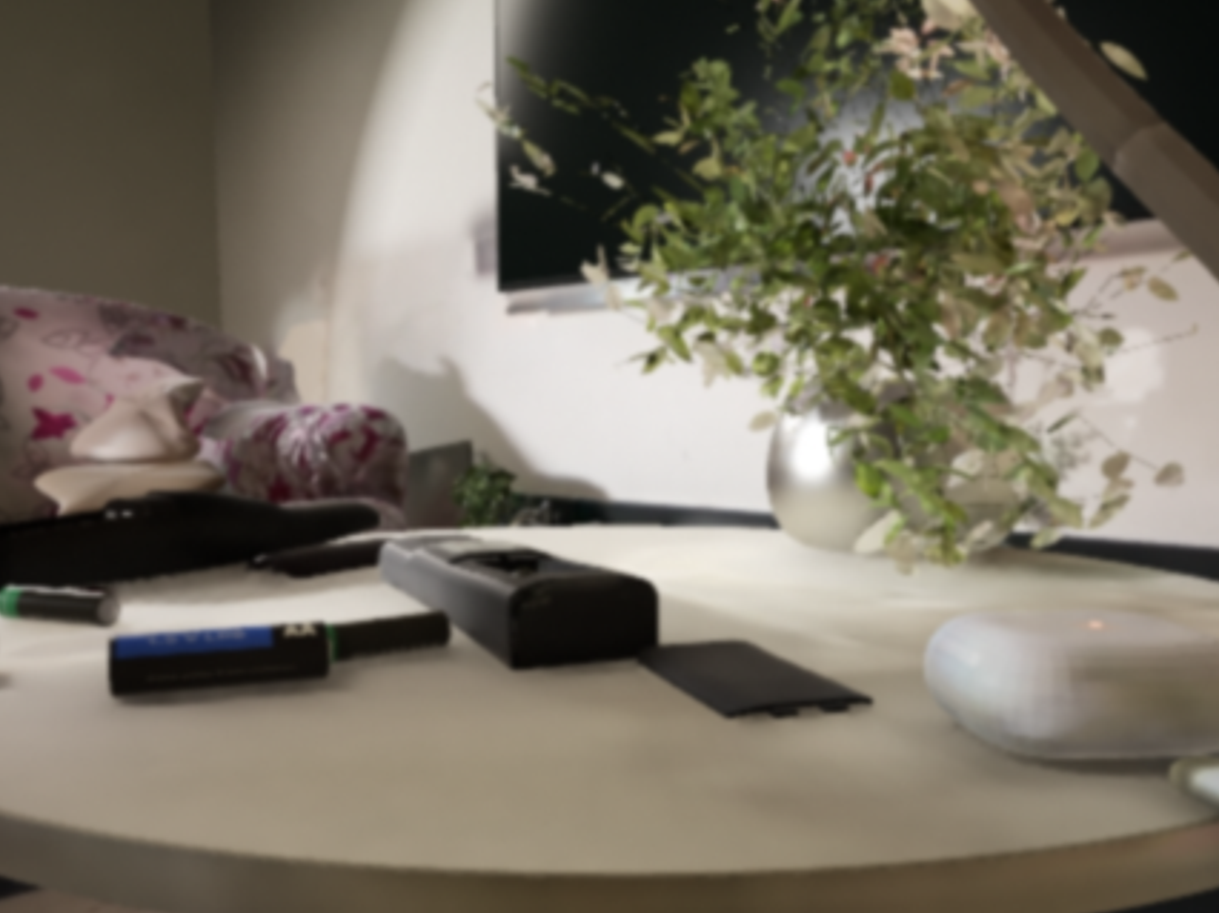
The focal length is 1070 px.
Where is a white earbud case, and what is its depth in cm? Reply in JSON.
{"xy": [1008, 682], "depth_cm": 19.2}
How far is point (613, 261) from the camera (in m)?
2.086
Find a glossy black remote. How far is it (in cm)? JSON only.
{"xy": [178, 536], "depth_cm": 42.1}
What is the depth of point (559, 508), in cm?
234.6
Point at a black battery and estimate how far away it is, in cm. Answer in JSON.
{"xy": [150, 674], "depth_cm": 24.2}
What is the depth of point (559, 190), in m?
2.189
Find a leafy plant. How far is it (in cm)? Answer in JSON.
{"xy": [905, 276], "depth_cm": 39.2}
